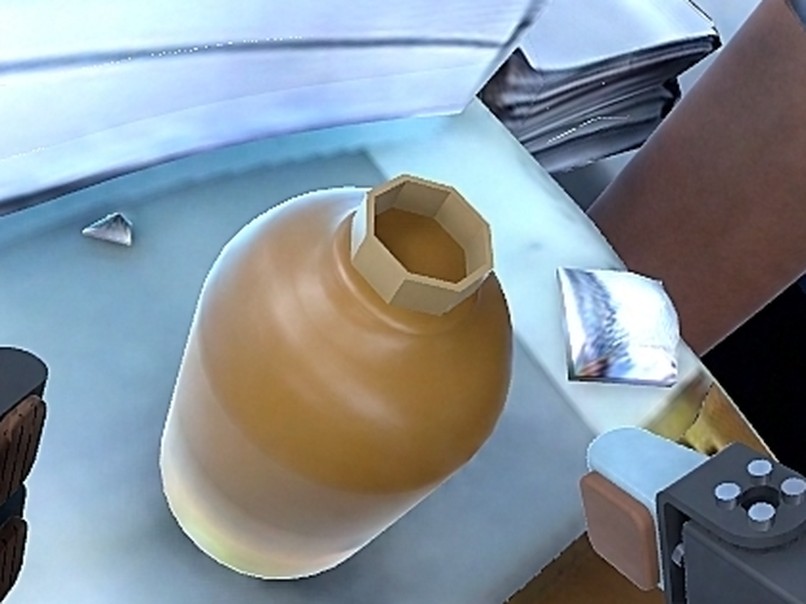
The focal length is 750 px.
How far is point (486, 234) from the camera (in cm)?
13.3
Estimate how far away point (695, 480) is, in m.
0.107
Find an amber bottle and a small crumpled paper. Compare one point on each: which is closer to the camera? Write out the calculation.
Amber bottle: pixel (400, 367), depth: about 12.9 cm
Small crumpled paper: pixel (607, 342), depth: about 29.2 cm
Depths: 12.9 < 29.2
Answer: amber bottle
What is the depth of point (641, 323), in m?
0.295
